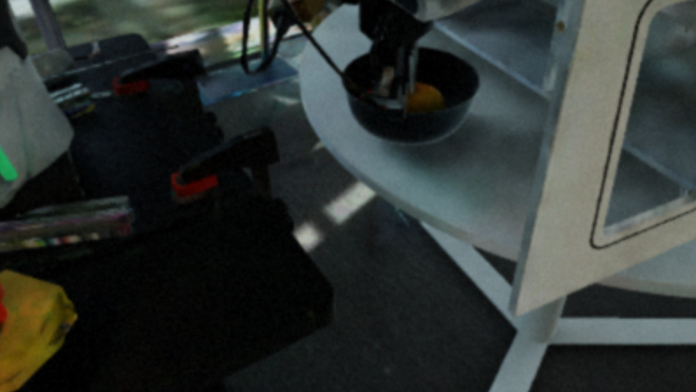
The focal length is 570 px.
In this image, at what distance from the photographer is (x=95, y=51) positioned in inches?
30.66

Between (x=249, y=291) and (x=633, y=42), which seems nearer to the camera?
(x=633, y=42)

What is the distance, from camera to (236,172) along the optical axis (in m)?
0.592

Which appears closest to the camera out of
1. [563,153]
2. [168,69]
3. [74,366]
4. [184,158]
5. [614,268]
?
[563,153]

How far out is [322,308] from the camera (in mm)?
454

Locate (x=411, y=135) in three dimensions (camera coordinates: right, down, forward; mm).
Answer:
(77, -72, 678)

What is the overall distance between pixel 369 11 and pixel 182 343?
1.075 ft

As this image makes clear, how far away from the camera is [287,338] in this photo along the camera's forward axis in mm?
451

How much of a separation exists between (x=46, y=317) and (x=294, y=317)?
0.169m

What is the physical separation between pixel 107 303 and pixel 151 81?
36.8 cm

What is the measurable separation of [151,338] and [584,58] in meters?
0.357

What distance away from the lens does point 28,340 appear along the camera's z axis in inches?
13.95

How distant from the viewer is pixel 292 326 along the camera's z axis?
1.461 feet

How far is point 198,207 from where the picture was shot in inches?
20.95

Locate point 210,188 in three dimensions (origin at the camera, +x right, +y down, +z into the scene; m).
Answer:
(-0.136, -0.008, 0.573)

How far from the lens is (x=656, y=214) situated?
1.461ft

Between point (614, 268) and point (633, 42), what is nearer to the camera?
point (633, 42)

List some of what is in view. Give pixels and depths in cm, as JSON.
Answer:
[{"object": "stop switch", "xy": [6, 322], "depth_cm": 36.4}, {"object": "black bowl", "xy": [418, 128], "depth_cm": 66.8}]
